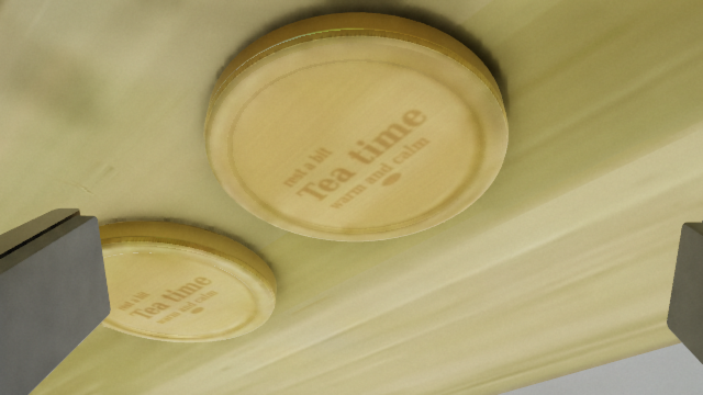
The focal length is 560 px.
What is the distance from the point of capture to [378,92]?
126mm

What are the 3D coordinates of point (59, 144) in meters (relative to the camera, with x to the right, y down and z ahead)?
(-0.078, -0.014, 0.152)

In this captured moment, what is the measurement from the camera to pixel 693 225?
0.266ft

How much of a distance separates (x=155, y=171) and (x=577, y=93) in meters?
0.115

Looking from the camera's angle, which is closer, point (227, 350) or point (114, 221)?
point (114, 221)

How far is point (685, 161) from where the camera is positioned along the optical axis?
0.158 meters

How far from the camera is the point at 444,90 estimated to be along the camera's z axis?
0.412 feet

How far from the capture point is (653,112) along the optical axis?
0.469ft

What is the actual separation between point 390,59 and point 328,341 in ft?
0.545

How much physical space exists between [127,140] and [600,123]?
4.89 inches

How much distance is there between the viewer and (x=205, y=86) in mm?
136

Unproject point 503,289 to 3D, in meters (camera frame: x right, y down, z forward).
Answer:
(0.058, 0.035, 0.216)

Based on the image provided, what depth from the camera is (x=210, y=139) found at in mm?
137

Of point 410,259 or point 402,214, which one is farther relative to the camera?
point 410,259

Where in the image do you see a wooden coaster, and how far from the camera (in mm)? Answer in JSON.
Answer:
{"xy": [321, 146], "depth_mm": 140}

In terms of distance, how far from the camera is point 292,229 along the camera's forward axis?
0.548 ft

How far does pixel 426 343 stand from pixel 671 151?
13.9cm

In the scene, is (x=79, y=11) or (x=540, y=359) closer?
(x=79, y=11)
